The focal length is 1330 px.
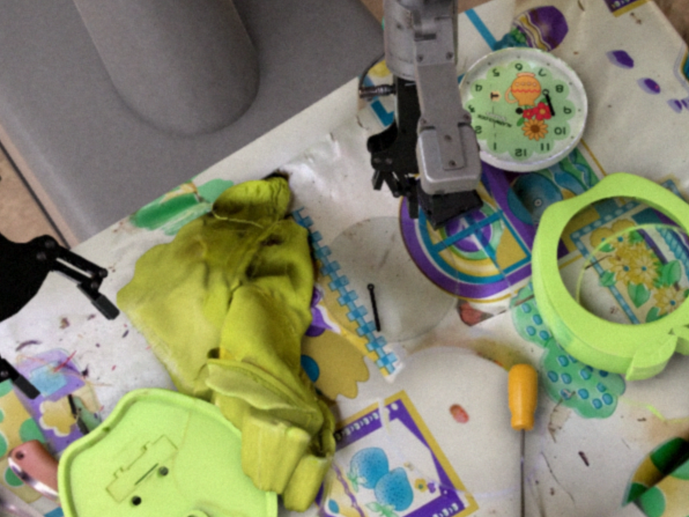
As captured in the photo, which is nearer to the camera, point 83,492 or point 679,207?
point 83,492

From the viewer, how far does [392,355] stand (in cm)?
113.8

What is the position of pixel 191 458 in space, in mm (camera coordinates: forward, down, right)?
(1078, 162, -124)

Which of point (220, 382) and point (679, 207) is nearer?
point (220, 382)

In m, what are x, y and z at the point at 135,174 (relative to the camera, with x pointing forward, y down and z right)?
(1.601, -0.102, -0.251)

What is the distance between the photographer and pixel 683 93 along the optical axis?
122.8 cm

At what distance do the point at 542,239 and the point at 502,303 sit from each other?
6.8 cm

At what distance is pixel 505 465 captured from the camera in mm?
1095

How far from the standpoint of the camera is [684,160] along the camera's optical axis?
47.42 inches

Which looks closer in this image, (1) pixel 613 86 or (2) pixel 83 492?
(2) pixel 83 492

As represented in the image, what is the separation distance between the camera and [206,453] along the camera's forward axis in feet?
3.540

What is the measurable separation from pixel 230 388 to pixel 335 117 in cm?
31.3

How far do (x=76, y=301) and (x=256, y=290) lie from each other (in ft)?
0.535

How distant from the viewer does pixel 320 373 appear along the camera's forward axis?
1.131m

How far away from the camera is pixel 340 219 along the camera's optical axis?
3.920 ft

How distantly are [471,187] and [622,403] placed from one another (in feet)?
0.908

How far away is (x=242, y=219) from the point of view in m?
1.173

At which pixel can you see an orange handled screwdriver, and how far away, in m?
(526, 389), 1.099 m

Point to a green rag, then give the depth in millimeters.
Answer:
[252,278], 1146 millimeters

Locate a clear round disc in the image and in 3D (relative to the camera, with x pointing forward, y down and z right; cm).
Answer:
[392, 266], at (117.3, 0.7, 4.2)
